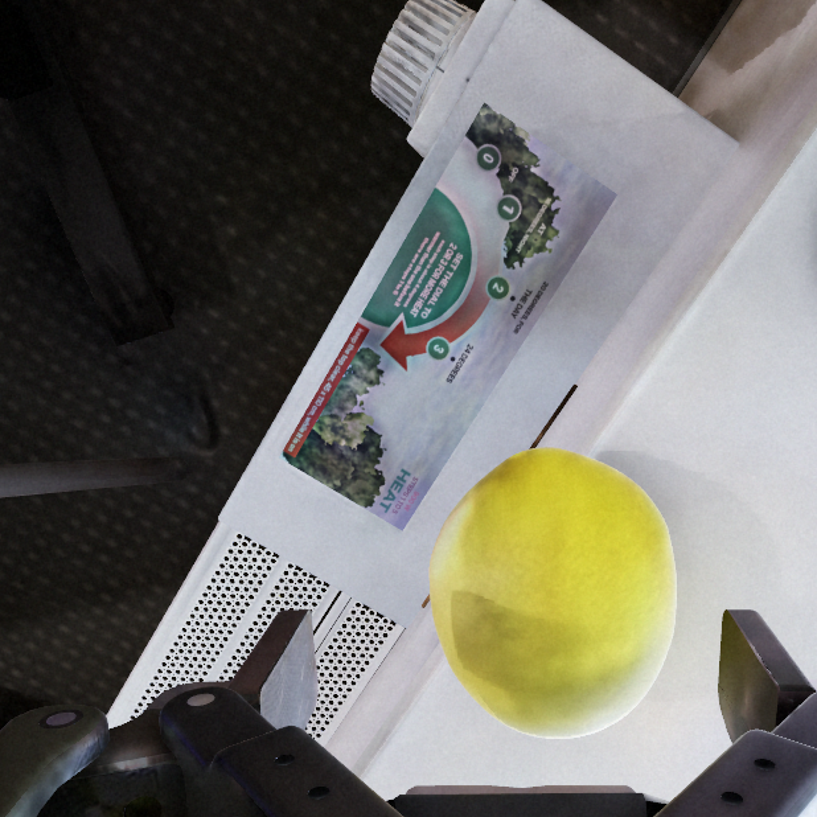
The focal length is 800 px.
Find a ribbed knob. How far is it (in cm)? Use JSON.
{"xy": [394, 72], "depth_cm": 38.7}
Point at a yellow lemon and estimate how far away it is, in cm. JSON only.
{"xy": [546, 661], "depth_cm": 19.4}
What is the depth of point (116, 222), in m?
0.901
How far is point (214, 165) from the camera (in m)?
0.956
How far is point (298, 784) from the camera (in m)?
0.094
